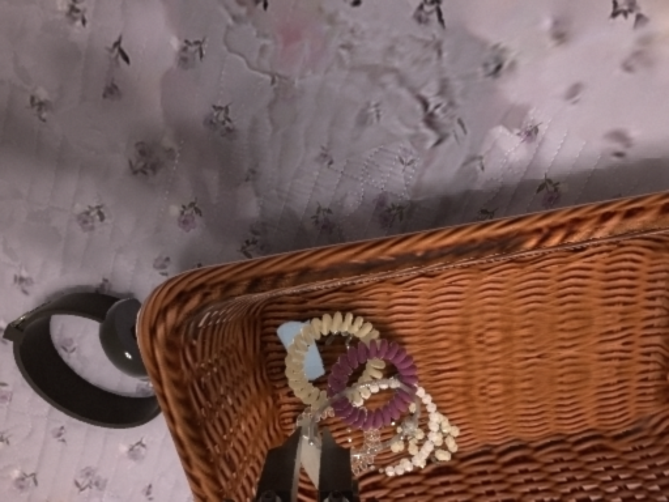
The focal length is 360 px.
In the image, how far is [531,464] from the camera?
0.725 feet

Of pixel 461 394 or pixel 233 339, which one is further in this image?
pixel 461 394

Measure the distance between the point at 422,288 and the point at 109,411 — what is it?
18.8cm

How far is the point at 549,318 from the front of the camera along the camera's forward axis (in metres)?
0.20

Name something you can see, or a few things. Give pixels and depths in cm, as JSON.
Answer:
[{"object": "white bead bracelet", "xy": [434, 425], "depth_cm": 20.7}, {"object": "black wristwatch", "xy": [33, 349], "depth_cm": 18.9}, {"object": "cream coil hair tie", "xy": [316, 327], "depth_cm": 18.1}, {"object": "thin silver bracelet", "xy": [408, 430], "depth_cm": 19.6}, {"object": "purple coil hair tie", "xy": [397, 354], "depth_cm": 18.4}]

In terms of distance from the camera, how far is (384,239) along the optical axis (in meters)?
0.14

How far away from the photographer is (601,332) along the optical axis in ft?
0.68

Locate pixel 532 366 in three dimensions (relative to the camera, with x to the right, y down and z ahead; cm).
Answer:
(11.7, 6.8, 21.3)

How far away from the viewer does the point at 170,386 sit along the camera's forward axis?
0.488ft

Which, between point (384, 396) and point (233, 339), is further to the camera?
point (384, 396)

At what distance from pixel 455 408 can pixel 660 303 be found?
12.9cm

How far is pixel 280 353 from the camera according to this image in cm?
20.7

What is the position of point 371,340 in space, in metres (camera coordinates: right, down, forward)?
(0.019, 0.045, 0.181)

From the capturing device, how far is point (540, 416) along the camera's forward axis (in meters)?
0.22

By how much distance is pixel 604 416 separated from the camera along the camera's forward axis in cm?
22.4

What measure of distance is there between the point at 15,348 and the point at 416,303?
20.6 cm
